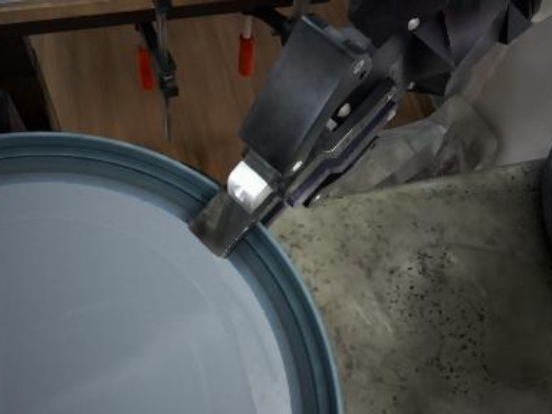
1. Is it more than 30 in from the camera to point x=341, y=201?
A) Yes
B) No
B) No
2. Is it more than 6 in from the camera to point x=325, y=393?
A) Yes
B) No
A) Yes
3. Is it more than 28 in from the camera to point x=477, y=127?
A) No
B) Yes
B) Yes
4. Is it more than 10 in from the camera to point x=189, y=2?
A) No
B) Yes
B) Yes
5. Is it more than 7.1 in from the camera to point x=384, y=357?
A) Yes
B) No
A) Yes
6. Kindly provide the distance between point x=384, y=357 and point x=325, y=393.
A) 3 in
B) 5 in
C) 2 in
D) 7 in
D) 7 in
7. Of point x=324, y=268 and point x=184, y=193, which sits deeper in the scene?
A) point x=184, y=193
B) point x=324, y=268
B) point x=324, y=268
